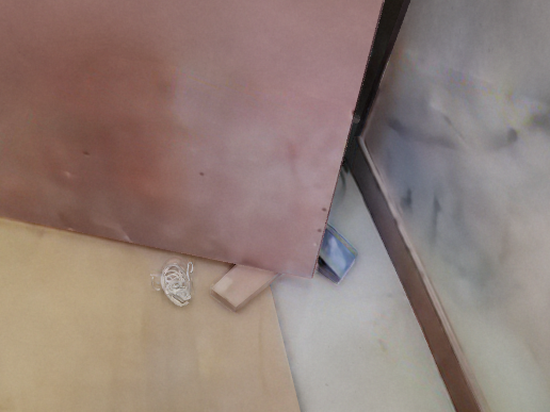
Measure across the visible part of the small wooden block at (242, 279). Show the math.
True span ≈ 6.4 cm
Edge pixels: (232, 267), (256, 295)
Span in the image = √((256 - 232)² + (295 - 267)²) = 37 px
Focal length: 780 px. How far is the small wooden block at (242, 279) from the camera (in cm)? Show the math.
Depth = focal length · true span / span in the image = 780 · 6.4 / 37 = 134.9 cm
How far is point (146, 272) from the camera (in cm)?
134.4
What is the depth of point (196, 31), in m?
1.029
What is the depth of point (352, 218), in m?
1.479
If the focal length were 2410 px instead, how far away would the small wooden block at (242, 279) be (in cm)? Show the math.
Depth = focal length · true span / span in the image = 2410 · 6.4 / 37 = 416.9 cm
